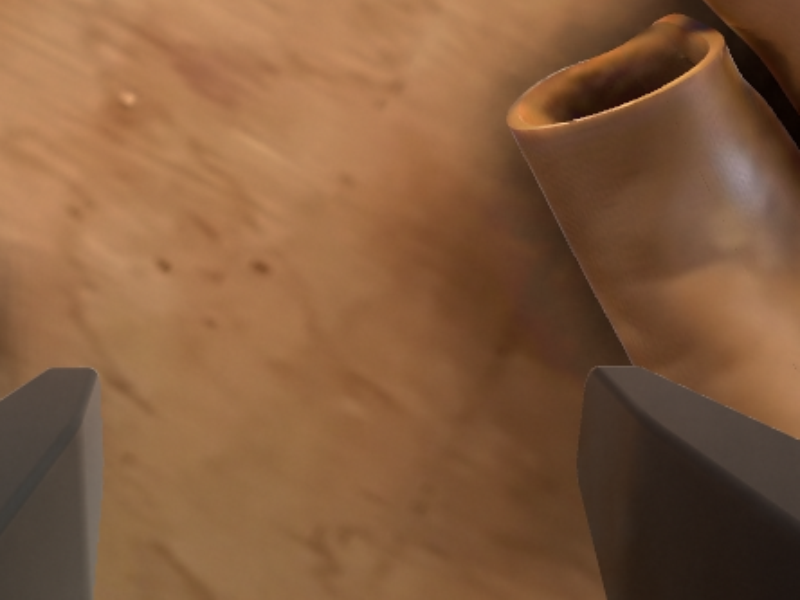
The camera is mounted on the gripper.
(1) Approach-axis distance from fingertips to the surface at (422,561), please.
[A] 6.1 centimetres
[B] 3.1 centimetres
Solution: [A]
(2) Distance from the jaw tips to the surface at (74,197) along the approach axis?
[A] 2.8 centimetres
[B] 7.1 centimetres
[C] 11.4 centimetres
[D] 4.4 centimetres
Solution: [B]
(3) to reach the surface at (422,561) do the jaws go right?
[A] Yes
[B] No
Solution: [A]
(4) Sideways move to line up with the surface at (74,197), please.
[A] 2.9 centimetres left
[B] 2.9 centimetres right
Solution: [A]
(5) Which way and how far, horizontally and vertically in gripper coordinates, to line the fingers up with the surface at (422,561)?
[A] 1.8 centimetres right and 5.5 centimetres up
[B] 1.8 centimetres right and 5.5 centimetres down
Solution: [B]
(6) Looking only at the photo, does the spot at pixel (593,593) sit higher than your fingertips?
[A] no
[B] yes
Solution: [A]
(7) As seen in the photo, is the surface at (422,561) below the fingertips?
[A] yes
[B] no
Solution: [A]
